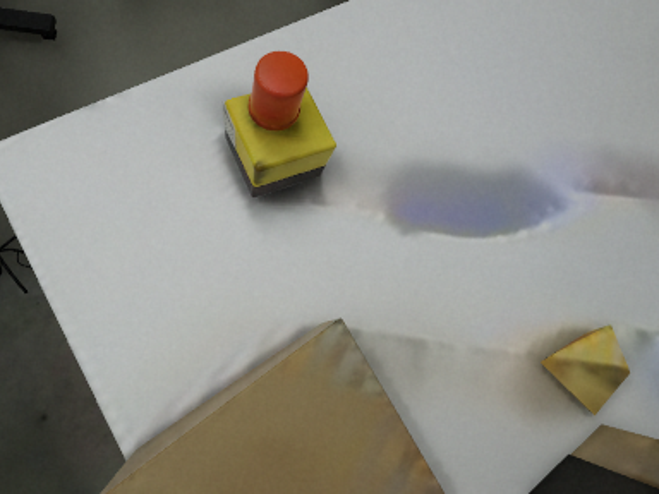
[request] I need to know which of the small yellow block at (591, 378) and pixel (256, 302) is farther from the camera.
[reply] the small yellow block at (591, 378)
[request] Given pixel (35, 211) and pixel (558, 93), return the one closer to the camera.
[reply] pixel (35, 211)
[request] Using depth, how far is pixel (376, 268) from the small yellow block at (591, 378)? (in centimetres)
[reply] 21.7 cm
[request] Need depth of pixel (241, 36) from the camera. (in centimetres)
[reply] 123.7 cm
